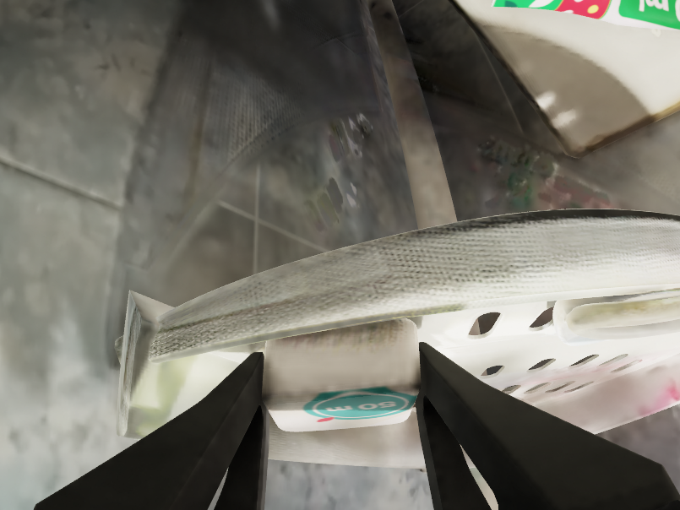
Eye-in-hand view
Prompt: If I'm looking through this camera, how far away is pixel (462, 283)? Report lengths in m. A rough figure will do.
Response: about 0.09 m

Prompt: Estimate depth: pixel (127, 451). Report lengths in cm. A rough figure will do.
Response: about 6 cm

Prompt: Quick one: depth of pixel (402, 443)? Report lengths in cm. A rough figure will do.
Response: about 19 cm

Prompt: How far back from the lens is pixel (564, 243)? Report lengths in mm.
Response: about 94 mm

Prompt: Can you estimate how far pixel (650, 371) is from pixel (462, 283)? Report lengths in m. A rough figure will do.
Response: about 0.16 m

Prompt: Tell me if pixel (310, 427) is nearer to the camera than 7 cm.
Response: no

